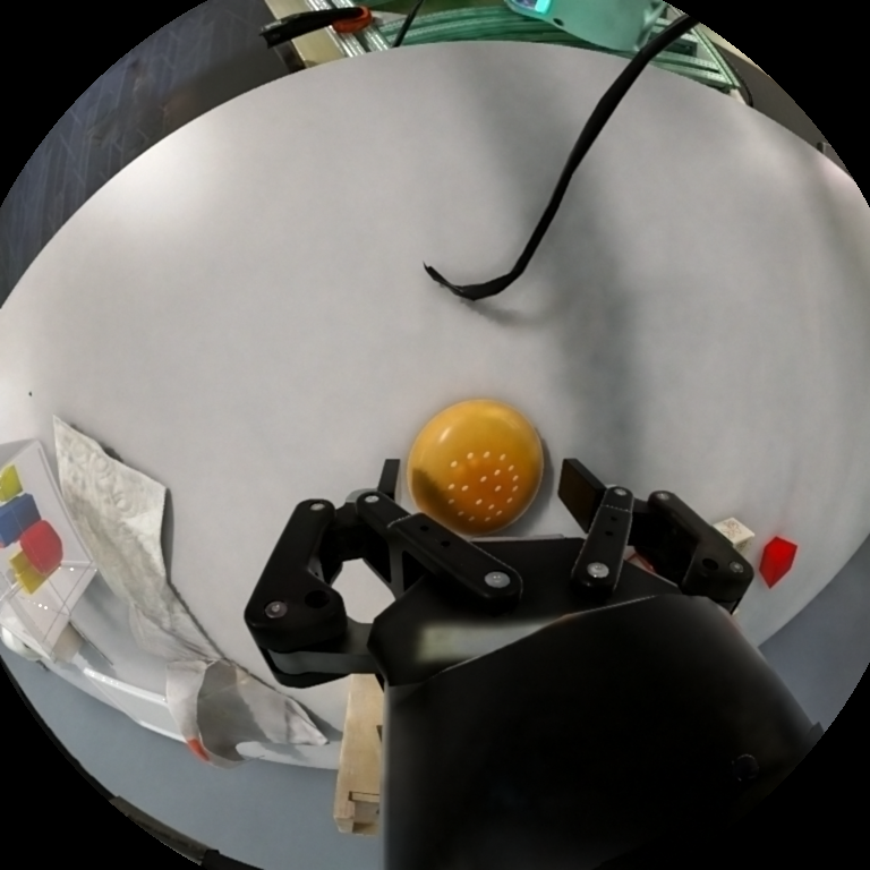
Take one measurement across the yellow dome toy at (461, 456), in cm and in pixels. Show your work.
Physical size: about 6.9 cm
Edge pixels: (421, 431), (532, 500)
Apparent size = sqrt((532 - 421)^2 + (500 - 431)^2) = 131 px
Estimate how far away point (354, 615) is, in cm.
21.2
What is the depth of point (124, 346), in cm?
14.6
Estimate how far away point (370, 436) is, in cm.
17.2
